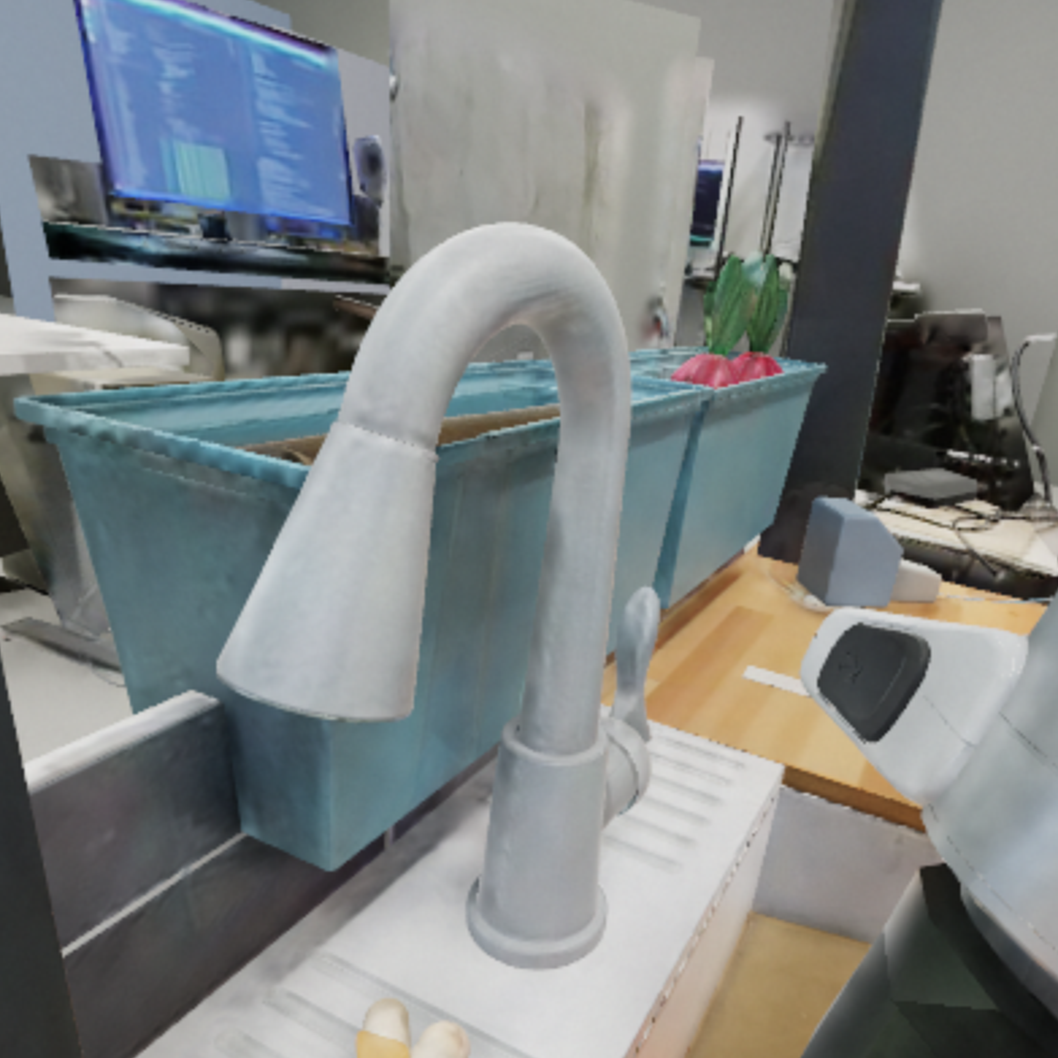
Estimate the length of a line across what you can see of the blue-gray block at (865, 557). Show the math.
True size ≈ 11.0 cm
Edges: (804, 544), (938, 574)
Apparent size = √((938 - 804)² + (574 - 544)²) = 137 px
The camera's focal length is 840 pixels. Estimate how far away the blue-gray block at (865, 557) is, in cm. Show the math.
Depth = focal length × true size / apparent size = 840 × 11.0 / 137 = 67.4 cm
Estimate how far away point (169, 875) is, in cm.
22.7
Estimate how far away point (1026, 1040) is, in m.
0.119
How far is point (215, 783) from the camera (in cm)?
23.4
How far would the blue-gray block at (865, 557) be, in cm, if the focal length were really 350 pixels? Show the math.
Depth = focal length × true size / apparent size = 350 × 11.0 / 137 = 28.1 cm
